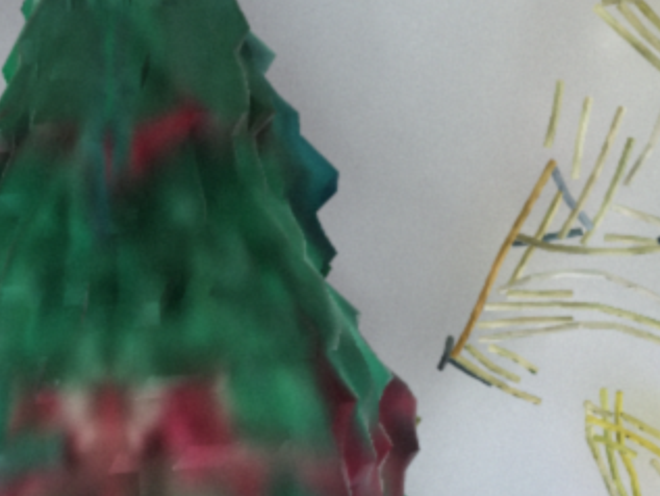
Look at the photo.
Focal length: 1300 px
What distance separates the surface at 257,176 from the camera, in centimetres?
13.9
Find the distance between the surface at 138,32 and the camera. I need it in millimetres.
134
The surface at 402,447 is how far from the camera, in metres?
0.146
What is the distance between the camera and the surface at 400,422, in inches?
5.9
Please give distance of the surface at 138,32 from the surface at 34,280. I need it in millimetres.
28
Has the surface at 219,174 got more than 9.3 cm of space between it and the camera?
Yes.
